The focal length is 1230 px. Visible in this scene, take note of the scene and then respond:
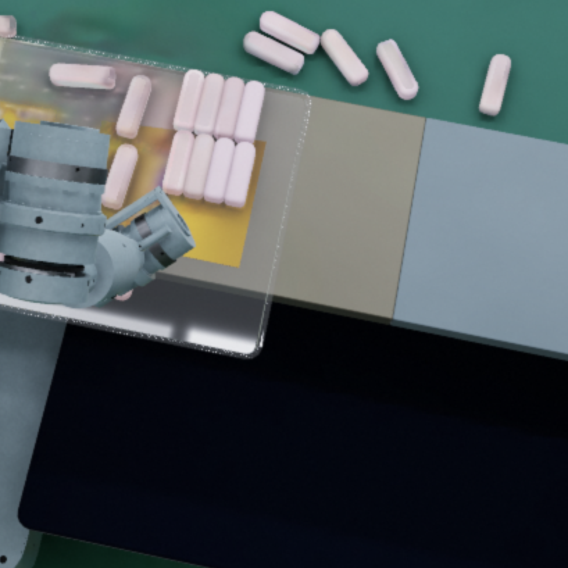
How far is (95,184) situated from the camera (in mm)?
1047

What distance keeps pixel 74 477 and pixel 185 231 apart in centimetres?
65.4

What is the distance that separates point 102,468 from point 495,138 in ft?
2.603

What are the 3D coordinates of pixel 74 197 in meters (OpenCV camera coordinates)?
(-0.178, -0.073, 1.036)

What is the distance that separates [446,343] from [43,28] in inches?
32.27

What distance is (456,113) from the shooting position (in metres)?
1.840

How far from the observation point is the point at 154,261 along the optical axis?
1429 mm

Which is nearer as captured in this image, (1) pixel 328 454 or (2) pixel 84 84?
(2) pixel 84 84

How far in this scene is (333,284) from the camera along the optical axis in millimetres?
1738

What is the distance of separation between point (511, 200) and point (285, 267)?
0.345 metres

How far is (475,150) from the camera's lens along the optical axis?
181.0 centimetres

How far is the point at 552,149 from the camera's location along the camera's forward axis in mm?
1817

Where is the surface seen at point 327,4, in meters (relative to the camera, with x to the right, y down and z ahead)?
(0.067, -0.432, 1.886)

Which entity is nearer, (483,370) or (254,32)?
(254,32)

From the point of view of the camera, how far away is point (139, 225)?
1427 millimetres

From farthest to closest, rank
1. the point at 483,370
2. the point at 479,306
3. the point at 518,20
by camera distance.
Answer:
the point at 483,370 > the point at 518,20 > the point at 479,306

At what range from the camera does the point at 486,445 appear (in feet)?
6.505
